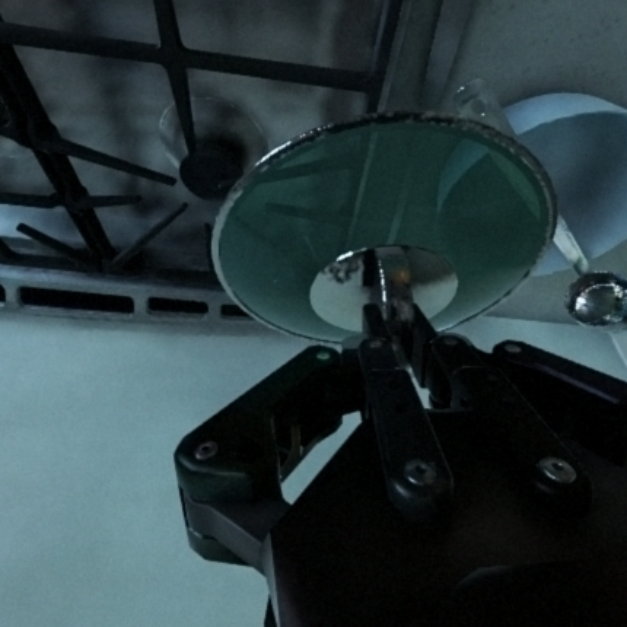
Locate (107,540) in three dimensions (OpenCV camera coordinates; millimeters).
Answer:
(-196, 209, 379)

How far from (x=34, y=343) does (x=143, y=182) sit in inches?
9.98

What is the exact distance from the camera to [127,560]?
373mm

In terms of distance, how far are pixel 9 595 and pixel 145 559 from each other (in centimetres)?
10.9

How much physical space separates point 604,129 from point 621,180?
0.163 ft

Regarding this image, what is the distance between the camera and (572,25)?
0.22 metres

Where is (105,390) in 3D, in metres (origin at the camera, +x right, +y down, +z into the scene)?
(-0.248, 0.083, 0.450)

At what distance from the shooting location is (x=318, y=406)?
121 millimetres

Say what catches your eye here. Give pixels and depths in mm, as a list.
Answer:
- steel ladle (605, 292): 343 mm
- glass lid (334, 199): 136 mm

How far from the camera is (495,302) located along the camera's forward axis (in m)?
0.22

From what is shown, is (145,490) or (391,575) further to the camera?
(145,490)

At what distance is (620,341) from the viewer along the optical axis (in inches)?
20.75

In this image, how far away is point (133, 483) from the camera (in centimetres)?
40.5

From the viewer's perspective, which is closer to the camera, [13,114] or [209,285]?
[13,114]

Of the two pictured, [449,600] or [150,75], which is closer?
[449,600]

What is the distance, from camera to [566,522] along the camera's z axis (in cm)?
6.6

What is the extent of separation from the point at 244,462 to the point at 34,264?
46.7 centimetres

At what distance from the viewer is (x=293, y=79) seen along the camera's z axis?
22.3 cm
